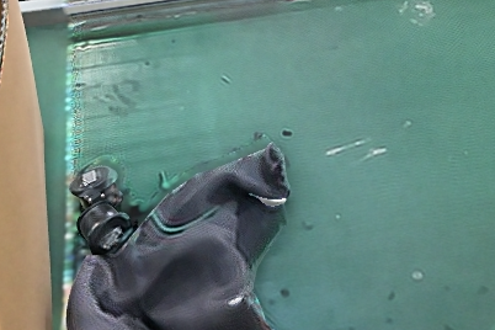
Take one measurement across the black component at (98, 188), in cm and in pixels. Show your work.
True span ≈ 3.1 cm
Edges: (73, 195), (115, 184)
Apparent span = √((115 - 73)² + (195 - 184)²) = 43 px
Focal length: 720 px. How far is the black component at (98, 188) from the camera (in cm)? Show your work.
Distance from the camera = focal length × true span / apparent span = 720 × 3.1 / 43 = 51.9 cm
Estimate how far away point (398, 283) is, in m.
0.49
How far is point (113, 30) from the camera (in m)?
0.71
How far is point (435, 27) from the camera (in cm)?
67.2
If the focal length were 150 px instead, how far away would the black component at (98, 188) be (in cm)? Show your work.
Distance from the camera = focal length × true span / apparent span = 150 × 3.1 / 43 = 10.8 cm
